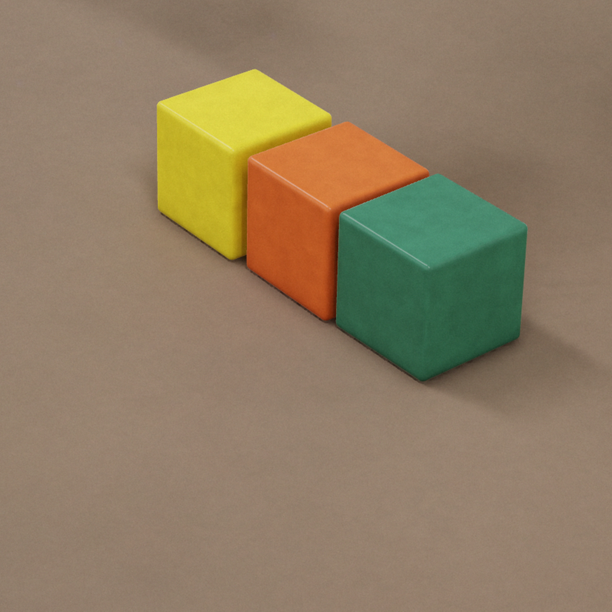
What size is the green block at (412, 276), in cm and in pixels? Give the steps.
True span ≈ 6.8 cm
Opposite edges: (337, 274), (524, 280)
Span in pixels = sqrt((524 - 337)^2 + (280 - 274)^2) = 187 px
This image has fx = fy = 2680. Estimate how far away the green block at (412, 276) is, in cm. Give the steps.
Distance = focal length * true span / span in pixels = 2680 * 6.8 / 187 = 97.5 cm
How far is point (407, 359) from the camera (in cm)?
96.9
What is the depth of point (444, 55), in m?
1.193
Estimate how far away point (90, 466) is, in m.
0.920
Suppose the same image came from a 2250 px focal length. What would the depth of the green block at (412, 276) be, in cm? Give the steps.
Distance = focal length * true span / span in pixels = 2250 * 6.8 / 187 = 81.8 cm
